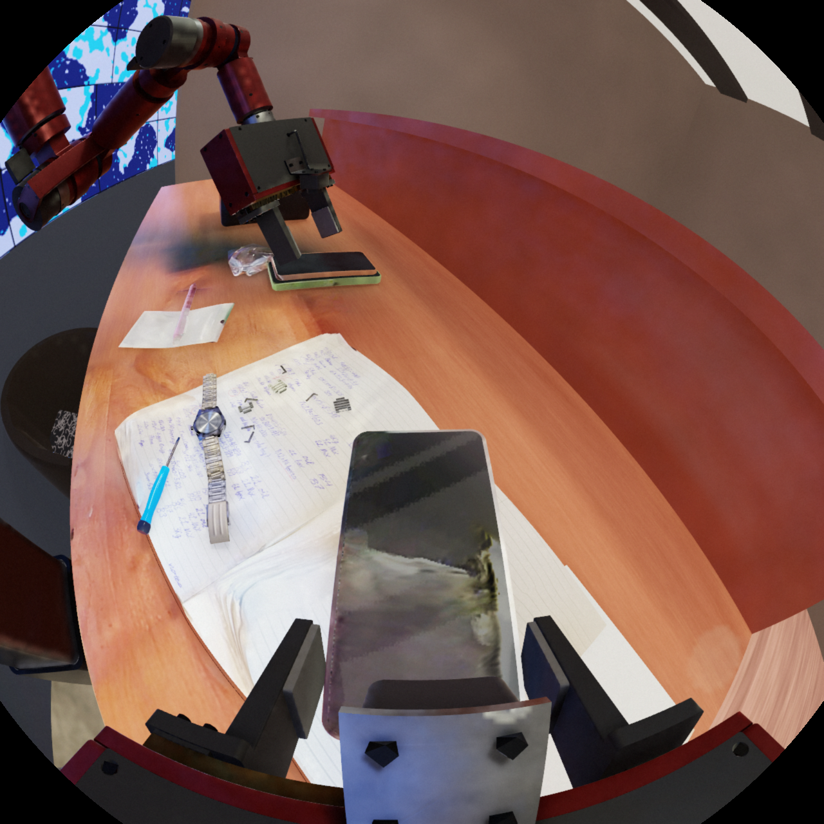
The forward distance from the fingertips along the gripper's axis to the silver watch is 149 mm.
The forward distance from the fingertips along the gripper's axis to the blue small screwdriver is 98 mm.
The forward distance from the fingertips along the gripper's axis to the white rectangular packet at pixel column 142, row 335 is 213 mm.
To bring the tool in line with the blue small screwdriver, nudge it left.
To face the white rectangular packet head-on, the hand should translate 321 mm to the left and 175 mm up.
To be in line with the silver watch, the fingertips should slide 168 mm to the left.
